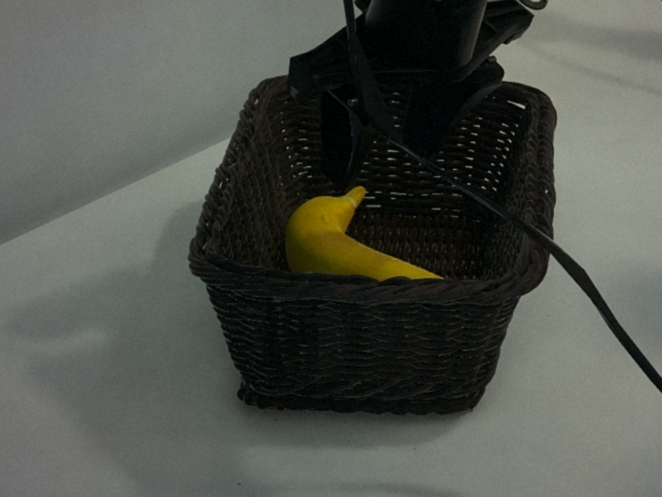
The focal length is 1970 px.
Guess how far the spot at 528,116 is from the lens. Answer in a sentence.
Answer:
From the look of it, the spot at 528,116 is 50 inches from the camera.
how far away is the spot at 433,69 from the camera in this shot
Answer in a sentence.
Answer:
The z-distance from the camera to the spot at 433,69 is 41 inches.
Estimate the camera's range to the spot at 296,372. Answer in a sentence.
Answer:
The distance from the camera to the spot at 296,372 is 43 inches.
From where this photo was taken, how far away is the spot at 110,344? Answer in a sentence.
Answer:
The camera is separated from the spot at 110,344 by 47 inches.
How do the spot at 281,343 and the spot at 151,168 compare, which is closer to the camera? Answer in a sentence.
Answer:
Depth-wise, of the spot at 281,343 and the spot at 151,168, the nearer is the spot at 281,343.
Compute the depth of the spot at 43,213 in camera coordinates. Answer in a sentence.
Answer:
Looking through the camera, the spot at 43,213 is about 53 inches away.
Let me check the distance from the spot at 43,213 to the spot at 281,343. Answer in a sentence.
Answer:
The straight-line distance between the spot at 43,213 and the spot at 281,343 is 13 inches.
